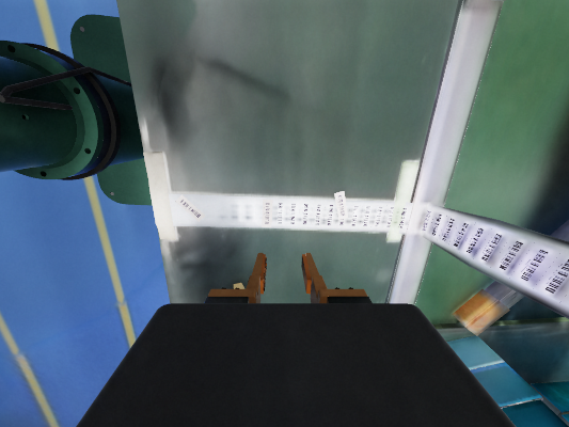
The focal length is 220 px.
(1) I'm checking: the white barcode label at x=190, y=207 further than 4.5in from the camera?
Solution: Yes.
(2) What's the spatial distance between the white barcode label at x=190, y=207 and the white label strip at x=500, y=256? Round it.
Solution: 11in.
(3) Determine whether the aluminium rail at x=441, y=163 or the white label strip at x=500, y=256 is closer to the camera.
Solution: The white label strip.
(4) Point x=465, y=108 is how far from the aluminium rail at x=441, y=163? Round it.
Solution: 2in.
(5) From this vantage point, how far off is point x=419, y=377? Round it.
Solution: 3in.
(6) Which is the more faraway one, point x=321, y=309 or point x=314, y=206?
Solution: Point x=314, y=206.
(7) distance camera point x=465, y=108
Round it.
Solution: 9in.
